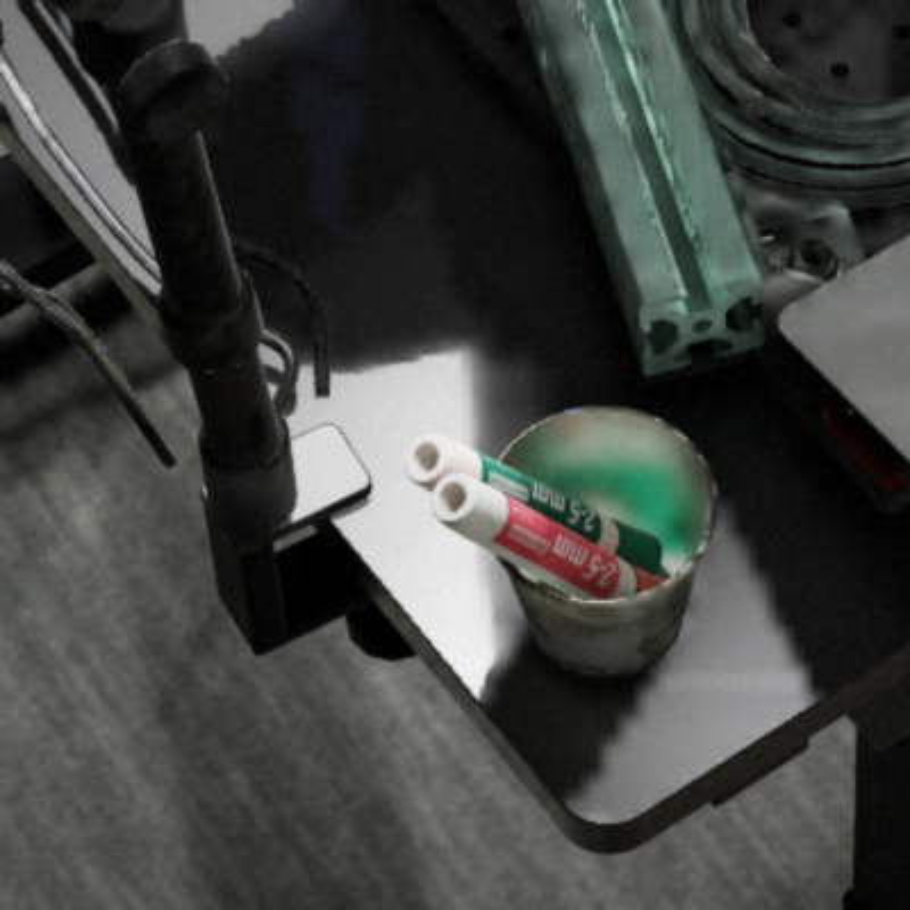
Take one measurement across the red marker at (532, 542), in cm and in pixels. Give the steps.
Physical size ≈ 1.7 cm
Opposite edges: (519, 568), (546, 518)
Size in pixels = √((546 - 519)² + (568 - 518)²) = 57 px
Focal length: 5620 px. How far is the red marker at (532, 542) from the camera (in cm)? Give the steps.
Distance from the camera = focal length · physical size / size in pixels = 5620 · 1.7 / 57 = 167.6 cm
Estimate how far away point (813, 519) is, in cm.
173.6
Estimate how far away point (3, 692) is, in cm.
286.0
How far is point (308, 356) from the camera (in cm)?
177.0
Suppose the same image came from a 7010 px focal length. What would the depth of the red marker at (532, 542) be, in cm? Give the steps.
Distance from the camera = focal length · physical size / size in pixels = 7010 · 1.7 / 57 = 209.1 cm
